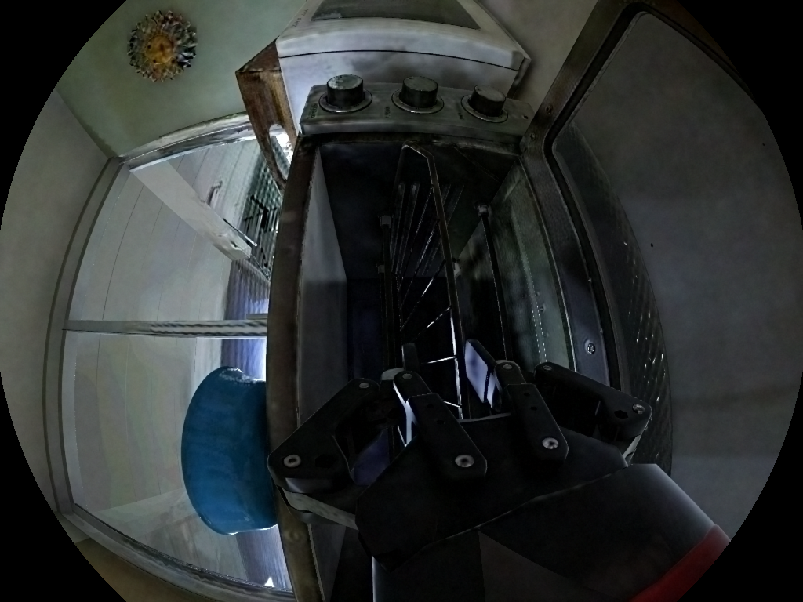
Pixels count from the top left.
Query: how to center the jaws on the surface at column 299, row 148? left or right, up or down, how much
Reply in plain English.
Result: You'd go 0.096m to the left and 0.140m up.
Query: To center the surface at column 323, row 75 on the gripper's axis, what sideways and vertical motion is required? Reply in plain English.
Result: Roughly 0.104m to the left and 0.271m up.
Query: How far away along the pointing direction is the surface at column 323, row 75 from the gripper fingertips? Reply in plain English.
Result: 0.156m or so.
